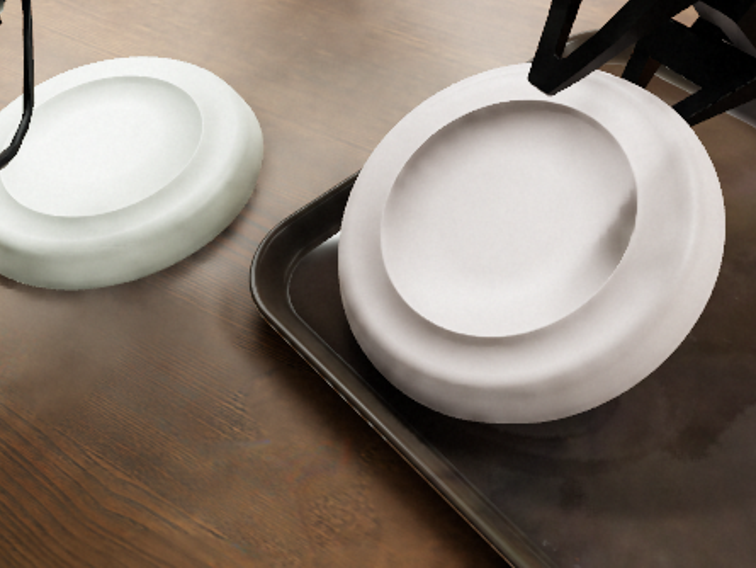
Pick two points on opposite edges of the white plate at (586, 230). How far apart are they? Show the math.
Actual size ≈ 17.4 cm
Opposite edges: (339, 243), (723, 243)
Apparent size = 723 - 339 = 384 px
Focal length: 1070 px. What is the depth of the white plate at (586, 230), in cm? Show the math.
Distance = focal length × actual size / apparent size = 1070 × 17.4 / 384 = 48.5 cm
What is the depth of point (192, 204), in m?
0.577
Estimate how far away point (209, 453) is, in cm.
48.8
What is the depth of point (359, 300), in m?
0.502
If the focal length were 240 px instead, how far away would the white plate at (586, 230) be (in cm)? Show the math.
Distance = focal length × actual size / apparent size = 240 × 17.4 / 384 = 10.9 cm
